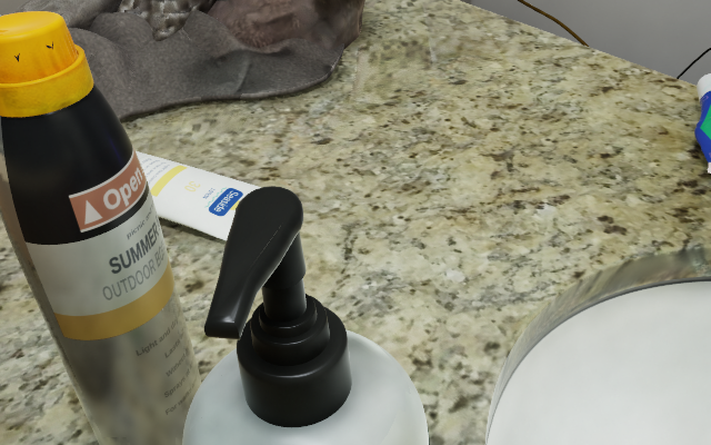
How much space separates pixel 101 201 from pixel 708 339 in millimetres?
381

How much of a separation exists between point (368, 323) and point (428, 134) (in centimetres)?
20.0

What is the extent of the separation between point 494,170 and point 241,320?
0.383m

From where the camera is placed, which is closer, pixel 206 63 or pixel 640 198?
pixel 640 198

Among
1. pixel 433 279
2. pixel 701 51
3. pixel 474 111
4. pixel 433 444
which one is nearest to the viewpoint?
pixel 433 444

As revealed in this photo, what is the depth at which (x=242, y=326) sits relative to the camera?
0.131m

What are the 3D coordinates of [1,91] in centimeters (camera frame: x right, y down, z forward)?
(-10.6, -3.9, 21.7)

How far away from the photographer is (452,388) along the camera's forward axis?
0.344m

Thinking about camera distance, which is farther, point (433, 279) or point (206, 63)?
point (206, 63)

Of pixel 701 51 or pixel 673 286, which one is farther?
pixel 701 51

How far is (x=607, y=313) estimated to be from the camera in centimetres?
43.4

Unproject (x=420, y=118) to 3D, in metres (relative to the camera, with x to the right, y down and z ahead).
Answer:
(0.050, -0.080, 0.555)

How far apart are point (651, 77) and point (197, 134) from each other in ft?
1.210

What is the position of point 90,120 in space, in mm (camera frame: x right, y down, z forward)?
(-86, -33, 233)

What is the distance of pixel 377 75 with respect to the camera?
0.620 m

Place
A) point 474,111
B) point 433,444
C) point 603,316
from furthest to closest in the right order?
point 474,111 → point 603,316 → point 433,444

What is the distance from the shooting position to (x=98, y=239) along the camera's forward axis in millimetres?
245

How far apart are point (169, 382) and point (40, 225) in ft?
0.302

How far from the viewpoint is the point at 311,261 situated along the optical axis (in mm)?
424

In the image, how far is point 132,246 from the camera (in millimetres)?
256

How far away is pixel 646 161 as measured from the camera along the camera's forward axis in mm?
491

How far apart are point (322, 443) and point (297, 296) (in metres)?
0.037

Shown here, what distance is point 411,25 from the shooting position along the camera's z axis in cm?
70.4
